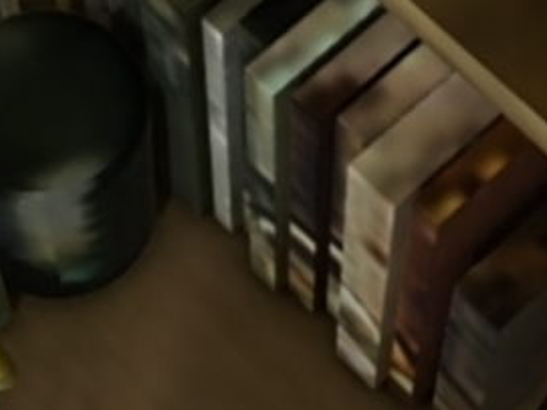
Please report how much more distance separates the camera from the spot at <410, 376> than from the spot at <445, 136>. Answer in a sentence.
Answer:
The distance from the camera to the spot at <410, 376> exceeds that to the spot at <445, 136> by 17.0 centimetres.
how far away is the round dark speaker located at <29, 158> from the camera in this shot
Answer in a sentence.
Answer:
The image puts the round dark speaker located at <29, 158> at a depth of 115.7 centimetres.
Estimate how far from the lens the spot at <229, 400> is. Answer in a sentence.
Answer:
The distance from the camera to the spot at <229, 400> is 126.8 centimetres.
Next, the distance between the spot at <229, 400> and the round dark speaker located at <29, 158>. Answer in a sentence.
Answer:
The spot at <229, 400> and the round dark speaker located at <29, 158> are 19.7 centimetres apart.
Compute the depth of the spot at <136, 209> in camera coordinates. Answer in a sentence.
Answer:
The estimated depth of the spot at <136, 209> from the camera is 123.5 centimetres.
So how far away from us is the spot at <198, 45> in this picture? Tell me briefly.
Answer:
The scene depth at the spot at <198, 45> is 112.0 centimetres.
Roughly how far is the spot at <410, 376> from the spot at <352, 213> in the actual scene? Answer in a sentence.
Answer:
The vector from the spot at <410, 376> to the spot at <352, 213> has a length of 16.3 centimetres.
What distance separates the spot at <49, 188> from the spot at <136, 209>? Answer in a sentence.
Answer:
The vector from the spot at <49, 188> to the spot at <136, 209> has a length of 9.0 centimetres.
